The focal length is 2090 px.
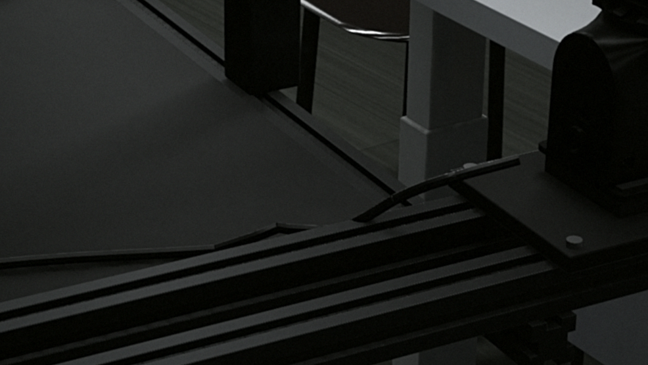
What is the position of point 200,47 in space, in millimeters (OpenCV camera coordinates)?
(-88, -97, 1500)

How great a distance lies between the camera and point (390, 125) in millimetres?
3197

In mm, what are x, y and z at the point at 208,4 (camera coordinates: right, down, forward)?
(-203, -312, 3669)

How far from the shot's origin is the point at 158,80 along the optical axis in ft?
4.66

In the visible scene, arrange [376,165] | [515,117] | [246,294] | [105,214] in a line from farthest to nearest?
[515,117] > [376,165] > [105,214] > [246,294]

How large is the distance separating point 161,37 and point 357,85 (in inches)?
73.22

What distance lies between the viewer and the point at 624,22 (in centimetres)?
114.3

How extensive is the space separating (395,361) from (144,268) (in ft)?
3.92

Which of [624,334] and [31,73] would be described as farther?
[624,334]

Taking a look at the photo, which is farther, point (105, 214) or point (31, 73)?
point (31, 73)

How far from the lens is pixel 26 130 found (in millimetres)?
1342

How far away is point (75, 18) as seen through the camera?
1.52m

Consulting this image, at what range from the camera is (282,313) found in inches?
42.55

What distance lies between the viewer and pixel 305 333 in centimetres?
106.3

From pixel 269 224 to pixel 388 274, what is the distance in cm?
9.2

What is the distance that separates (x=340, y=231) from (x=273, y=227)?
42 mm

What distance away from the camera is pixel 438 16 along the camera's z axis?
2096 mm

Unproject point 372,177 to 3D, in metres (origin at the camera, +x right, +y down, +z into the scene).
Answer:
(0.030, -0.003, 1.305)

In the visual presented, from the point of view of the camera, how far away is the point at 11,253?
3.899 feet

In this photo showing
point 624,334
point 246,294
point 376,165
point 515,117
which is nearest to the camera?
point 246,294

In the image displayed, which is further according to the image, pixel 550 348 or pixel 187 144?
pixel 187 144

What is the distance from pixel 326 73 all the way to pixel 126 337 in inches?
90.69

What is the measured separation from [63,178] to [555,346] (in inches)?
12.92
